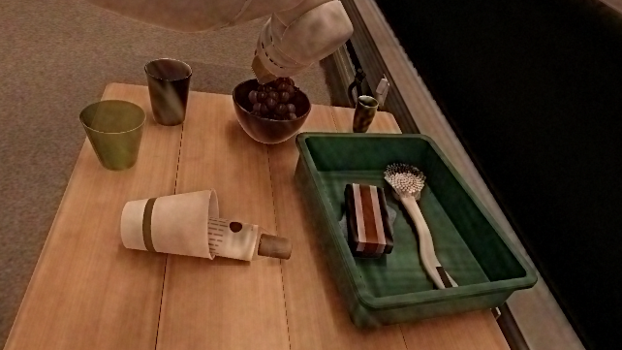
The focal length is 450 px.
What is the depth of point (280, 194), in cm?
73.4
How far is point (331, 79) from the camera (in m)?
2.05
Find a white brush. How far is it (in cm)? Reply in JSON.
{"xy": [403, 176], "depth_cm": 77.4}
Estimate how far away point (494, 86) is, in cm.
97.4
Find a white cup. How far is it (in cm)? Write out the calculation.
Pixel: (161, 217)
Edge pixels: (122, 214), (207, 223)
Size in the image = √((207 − 122)² + (223 − 214)²) = 85 px
Actual size ≈ 10.8 cm
Depth = focal length × actual size ÷ size in the image = 450 × 10.8 ÷ 85 = 57.2 cm
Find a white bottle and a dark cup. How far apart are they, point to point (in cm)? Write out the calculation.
White bottle: at (252, 248), depth ≈ 58.9 cm
Dark cup: at (162, 90), depth ≈ 74.6 cm
Difference in the image plane ≈ 29.6 cm
Depth difference = 74.6 − 58.9 = 15.7 cm
Total distance = √(difference in the image plane² + depth difference²) = √(29.6² + 15.7²) = 33.5 cm
